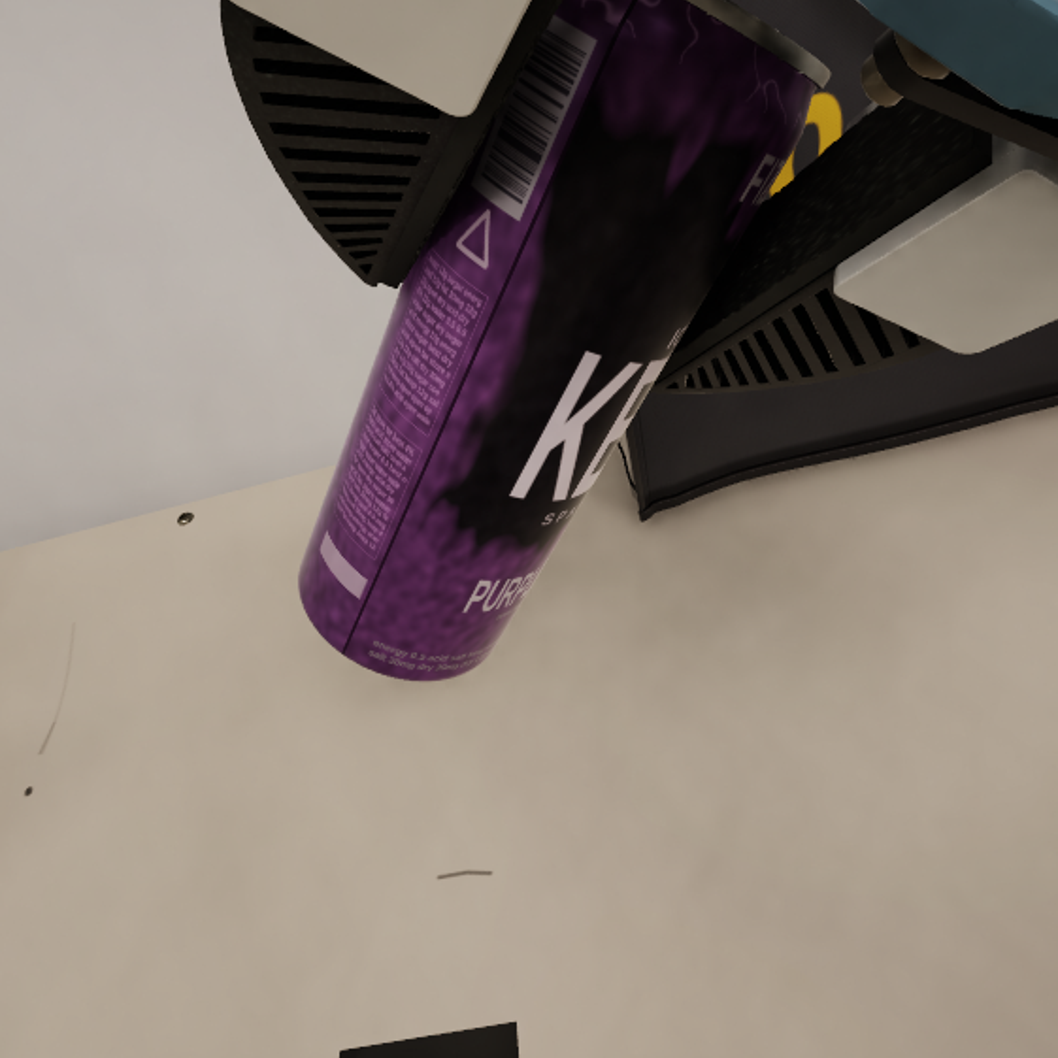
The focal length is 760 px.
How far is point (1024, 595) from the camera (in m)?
0.37
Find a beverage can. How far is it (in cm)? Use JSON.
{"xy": [662, 110], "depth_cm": 11.3}
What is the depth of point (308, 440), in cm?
54.8
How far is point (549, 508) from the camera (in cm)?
16.2
